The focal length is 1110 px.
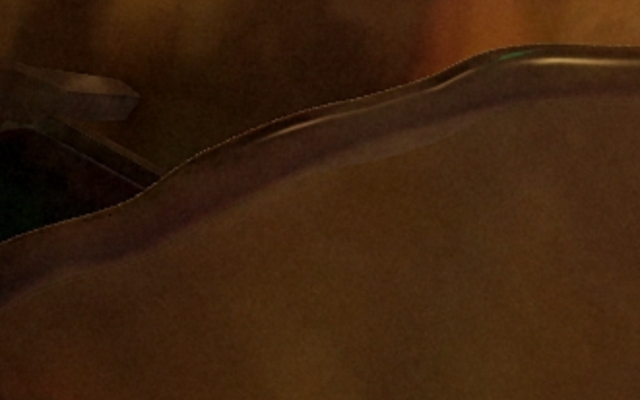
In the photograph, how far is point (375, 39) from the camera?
121.1cm

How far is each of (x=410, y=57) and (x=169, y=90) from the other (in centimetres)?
26.7

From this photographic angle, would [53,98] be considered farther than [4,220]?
Yes

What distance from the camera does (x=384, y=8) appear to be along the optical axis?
120.8cm

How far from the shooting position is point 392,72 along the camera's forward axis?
1214 mm

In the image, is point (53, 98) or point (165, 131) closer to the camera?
point (53, 98)

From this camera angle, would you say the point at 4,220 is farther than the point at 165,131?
No

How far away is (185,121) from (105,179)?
0.468m

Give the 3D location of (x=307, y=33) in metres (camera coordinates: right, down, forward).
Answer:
(-0.014, -0.182, 1.209)

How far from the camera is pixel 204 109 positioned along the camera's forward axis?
1.215 metres

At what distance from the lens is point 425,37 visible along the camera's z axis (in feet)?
3.974

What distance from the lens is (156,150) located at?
3.997ft

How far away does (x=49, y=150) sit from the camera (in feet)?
2.461

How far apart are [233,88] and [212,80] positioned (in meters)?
0.025

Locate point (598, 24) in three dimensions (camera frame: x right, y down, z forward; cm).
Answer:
(30.6, -19.3, 121.2)

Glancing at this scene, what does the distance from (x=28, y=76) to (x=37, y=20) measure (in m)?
0.506

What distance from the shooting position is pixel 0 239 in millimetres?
734
